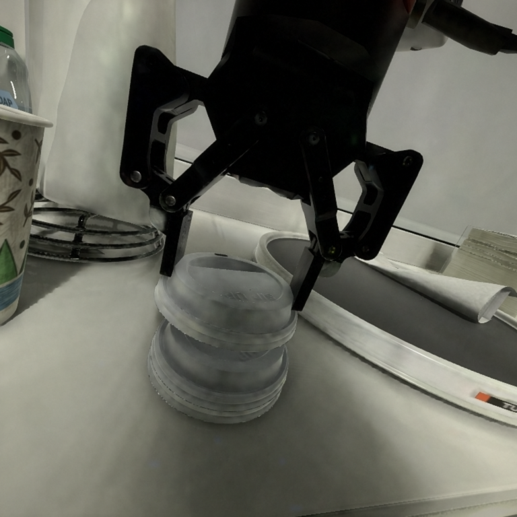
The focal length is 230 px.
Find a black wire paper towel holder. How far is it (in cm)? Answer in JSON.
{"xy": [82, 230], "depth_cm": 21.0}
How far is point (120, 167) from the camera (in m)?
0.11
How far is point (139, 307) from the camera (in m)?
0.18
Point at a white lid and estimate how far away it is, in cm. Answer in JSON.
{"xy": [215, 296], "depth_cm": 11.4}
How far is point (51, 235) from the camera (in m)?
0.24
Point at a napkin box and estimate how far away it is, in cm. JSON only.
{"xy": [467, 242], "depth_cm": 67.3}
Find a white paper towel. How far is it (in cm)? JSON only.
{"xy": [489, 297], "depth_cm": 32.0}
